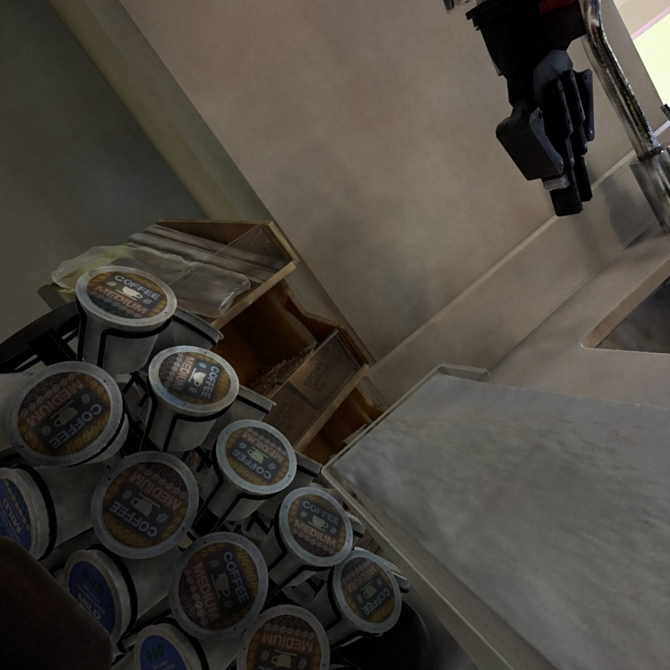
What's the range from the camera to the faucet spout located at x=591, y=16? Round it.
Answer:
59 centimetres
What's the range from the camera to the point at x=97, y=220? Round it.
Answer:
91 centimetres
What's the range from the camera to the point at x=462, y=499? Round it.
Answer:
18 centimetres
What's the range from the camera to the point at x=326, y=194? Round it.
Answer:
61 centimetres
What's the range from the camera to the point at x=487, y=19? Round it.
Answer:
35 centimetres
What's the range from the camera to the point at x=289, y=221? Round it.
Answer:
59 centimetres
What distance separates the faucet spout located at x=591, y=16 from the point at x=97, y=220? Round it.
Answer:
84 centimetres
